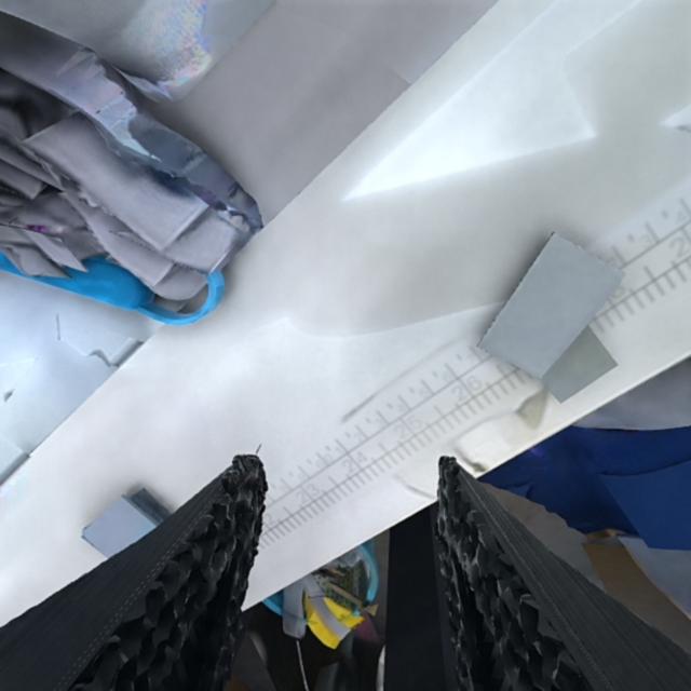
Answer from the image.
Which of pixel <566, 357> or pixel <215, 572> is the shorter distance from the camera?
Pixel <215, 572>

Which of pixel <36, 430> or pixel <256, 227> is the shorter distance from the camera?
Pixel <256, 227>

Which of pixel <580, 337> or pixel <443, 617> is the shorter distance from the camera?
Pixel <580, 337>

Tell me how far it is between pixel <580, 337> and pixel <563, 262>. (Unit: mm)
Around 26 mm

